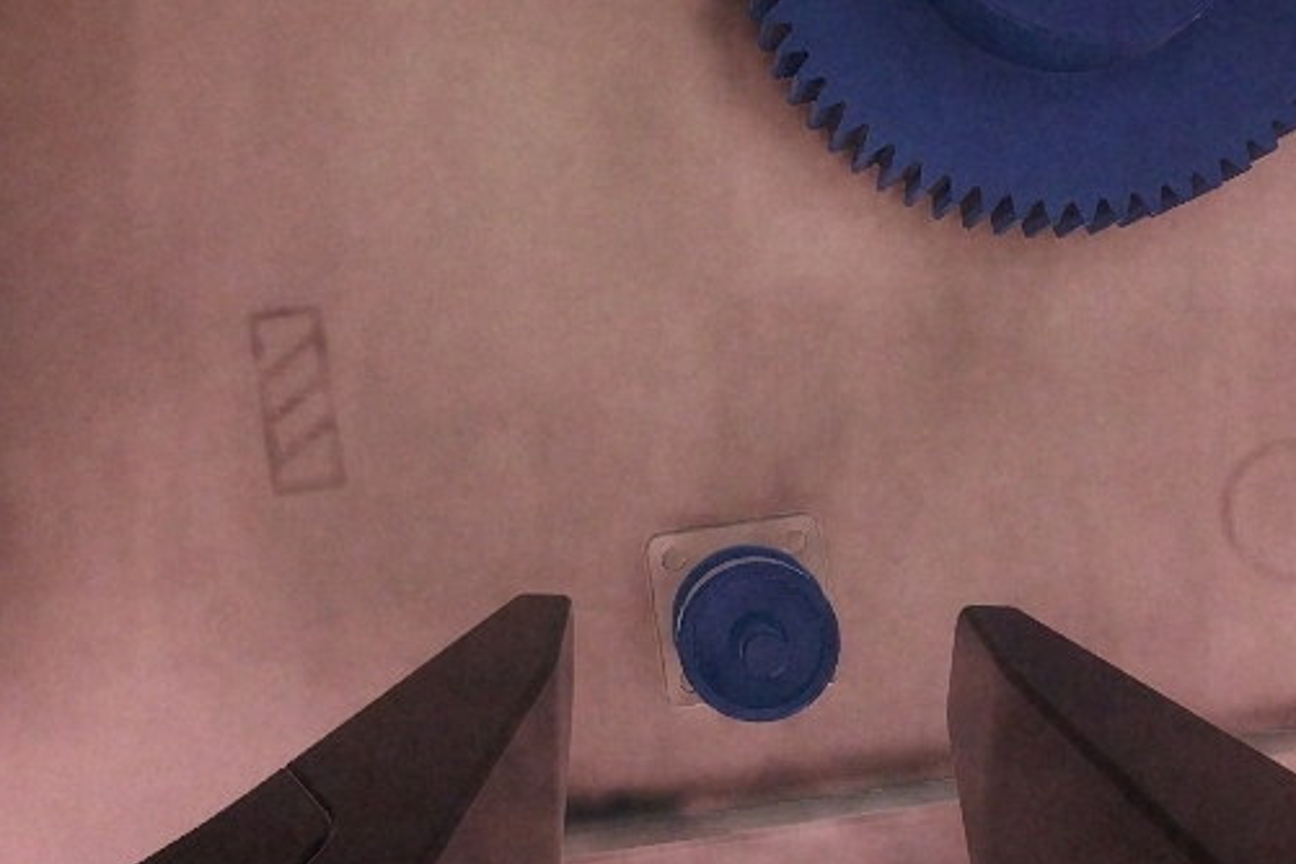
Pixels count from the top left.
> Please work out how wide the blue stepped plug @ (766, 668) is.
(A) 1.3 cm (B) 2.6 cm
A
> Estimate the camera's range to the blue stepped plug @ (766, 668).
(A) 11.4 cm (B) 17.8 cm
A
